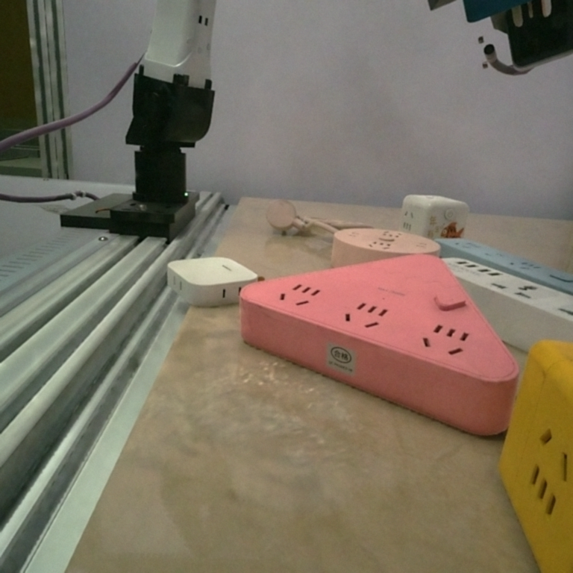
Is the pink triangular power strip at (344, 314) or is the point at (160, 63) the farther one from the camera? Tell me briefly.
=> That would be the point at (160, 63).
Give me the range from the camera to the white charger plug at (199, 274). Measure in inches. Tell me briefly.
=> Its depth is about 13.4 inches.
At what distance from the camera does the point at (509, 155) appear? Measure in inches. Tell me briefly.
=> 35.2 inches, roughly.
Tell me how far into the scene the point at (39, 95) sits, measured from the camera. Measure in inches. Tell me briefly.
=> The camera is 33.3 inches from the point at (39, 95).
